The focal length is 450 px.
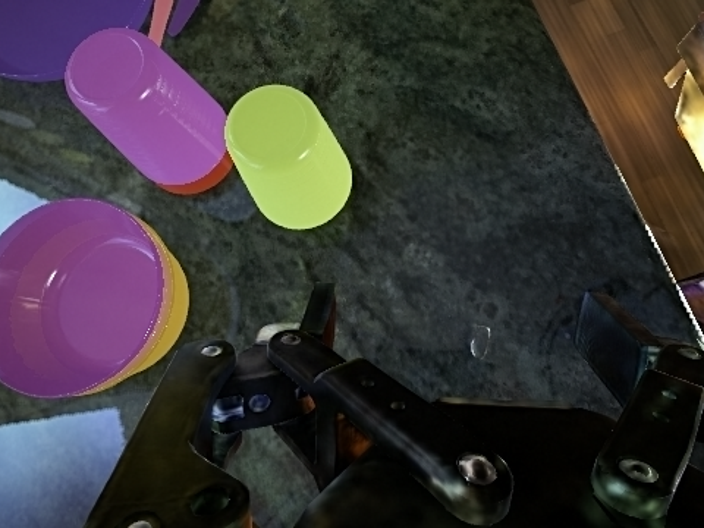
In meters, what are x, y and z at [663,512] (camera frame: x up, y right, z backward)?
(-0.038, 0.048, -0.068)

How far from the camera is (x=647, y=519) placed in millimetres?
68

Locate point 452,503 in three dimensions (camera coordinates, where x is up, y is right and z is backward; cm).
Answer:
(-3.7, 1.5, -6.8)

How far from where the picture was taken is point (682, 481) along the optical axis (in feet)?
0.251

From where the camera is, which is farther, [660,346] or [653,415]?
[660,346]

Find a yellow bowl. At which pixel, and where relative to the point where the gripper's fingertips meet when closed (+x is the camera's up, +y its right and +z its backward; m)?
[166, 270], offset (0.009, -0.150, -0.110)

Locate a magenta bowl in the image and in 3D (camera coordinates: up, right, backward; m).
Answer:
(34, 302), at (-0.027, -0.215, -0.317)

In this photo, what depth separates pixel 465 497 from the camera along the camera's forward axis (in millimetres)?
66

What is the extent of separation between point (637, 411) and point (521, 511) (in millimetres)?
33

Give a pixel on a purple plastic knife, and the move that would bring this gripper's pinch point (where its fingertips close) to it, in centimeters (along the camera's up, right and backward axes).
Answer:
(178, 21), offset (21.3, -18.1, -21.0)

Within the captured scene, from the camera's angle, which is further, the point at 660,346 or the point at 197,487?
the point at 660,346

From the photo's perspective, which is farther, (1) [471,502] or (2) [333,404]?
(2) [333,404]

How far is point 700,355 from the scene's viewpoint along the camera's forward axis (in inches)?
4.31

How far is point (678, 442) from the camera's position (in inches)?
3.02

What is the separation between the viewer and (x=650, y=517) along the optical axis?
0.221 feet

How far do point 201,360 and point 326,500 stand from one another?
0.048 metres

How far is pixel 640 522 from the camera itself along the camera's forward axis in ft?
0.223

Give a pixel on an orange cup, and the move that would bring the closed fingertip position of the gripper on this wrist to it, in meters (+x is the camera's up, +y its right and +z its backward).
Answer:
(211, 178), offset (0.077, -0.142, -0.173)

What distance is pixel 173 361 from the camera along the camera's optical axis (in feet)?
0.345
